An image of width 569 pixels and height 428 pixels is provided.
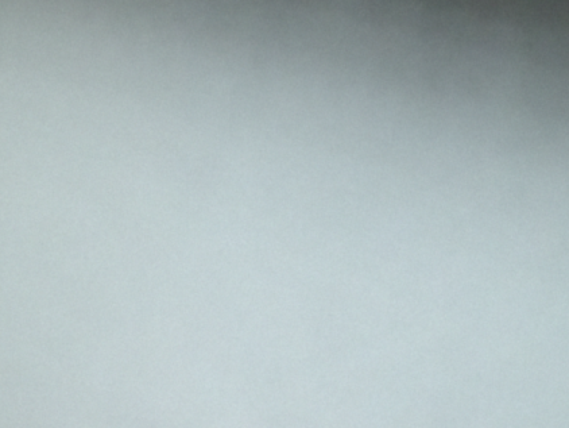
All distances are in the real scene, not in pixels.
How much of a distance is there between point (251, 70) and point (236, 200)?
24 millimetres

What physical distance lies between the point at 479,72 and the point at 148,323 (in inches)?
3.47

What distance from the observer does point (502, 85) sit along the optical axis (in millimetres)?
510

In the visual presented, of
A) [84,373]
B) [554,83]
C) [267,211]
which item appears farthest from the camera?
[84,373]

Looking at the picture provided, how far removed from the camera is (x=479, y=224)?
1.708ft

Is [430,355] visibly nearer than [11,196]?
Yes

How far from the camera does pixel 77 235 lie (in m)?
0.570

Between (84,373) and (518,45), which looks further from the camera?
(84,373)

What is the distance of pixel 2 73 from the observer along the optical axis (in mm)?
568

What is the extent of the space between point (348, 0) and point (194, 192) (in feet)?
0.165

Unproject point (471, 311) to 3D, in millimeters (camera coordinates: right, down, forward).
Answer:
(30, 16, 527)

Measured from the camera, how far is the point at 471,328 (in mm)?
528

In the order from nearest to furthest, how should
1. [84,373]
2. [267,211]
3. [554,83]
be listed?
[554,83]
[267,211]
[84,373]

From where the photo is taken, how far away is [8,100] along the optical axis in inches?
22.41

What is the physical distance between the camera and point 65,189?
56.8 cm

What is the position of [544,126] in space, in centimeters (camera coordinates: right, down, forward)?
(4.1, -1.4, 50.8)

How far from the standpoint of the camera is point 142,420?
1.886 ft

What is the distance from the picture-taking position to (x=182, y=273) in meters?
0.559

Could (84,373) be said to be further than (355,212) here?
Yes

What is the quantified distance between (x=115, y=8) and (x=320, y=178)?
4.7 cm

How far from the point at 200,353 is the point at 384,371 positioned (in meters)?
0.038

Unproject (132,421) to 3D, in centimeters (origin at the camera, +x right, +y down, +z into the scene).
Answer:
(-2.7, 3.7, 57.6)

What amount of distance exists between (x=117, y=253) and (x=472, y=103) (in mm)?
82
